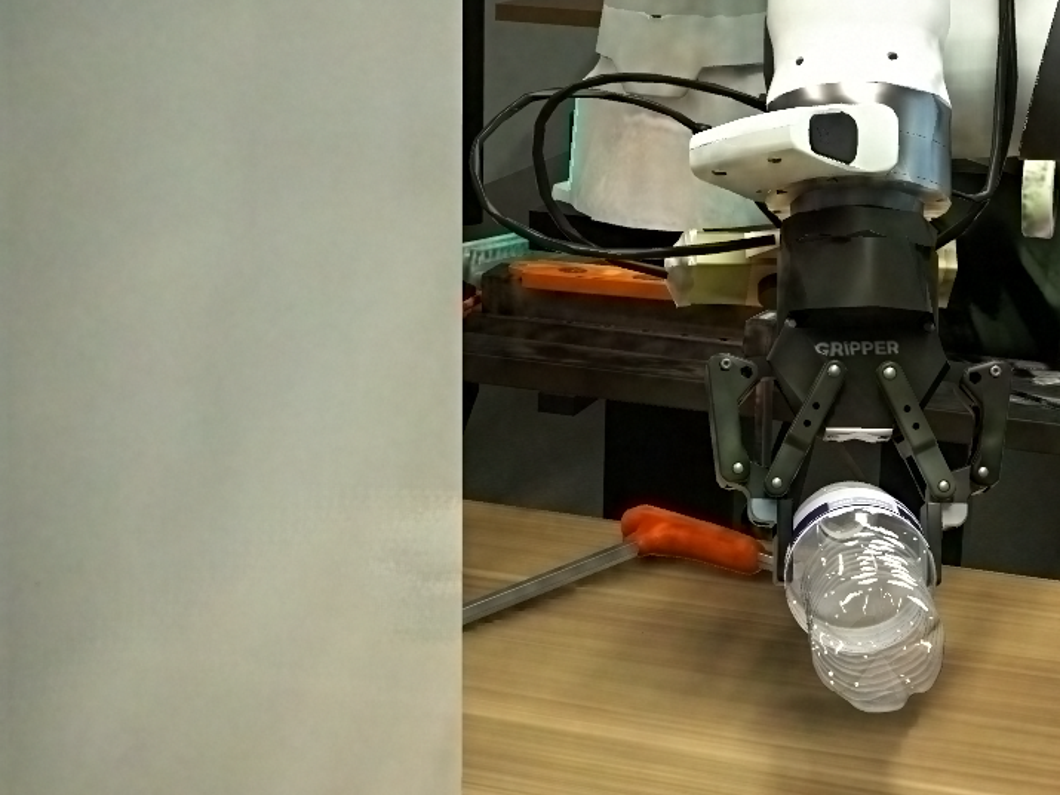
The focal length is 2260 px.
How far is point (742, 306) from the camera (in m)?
1.377
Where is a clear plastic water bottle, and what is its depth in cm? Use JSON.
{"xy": [885, 648], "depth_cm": 91.5}
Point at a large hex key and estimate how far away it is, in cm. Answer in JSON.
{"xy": [685, 543], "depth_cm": 124.7}
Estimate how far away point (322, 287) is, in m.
0.643
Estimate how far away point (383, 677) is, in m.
0.711
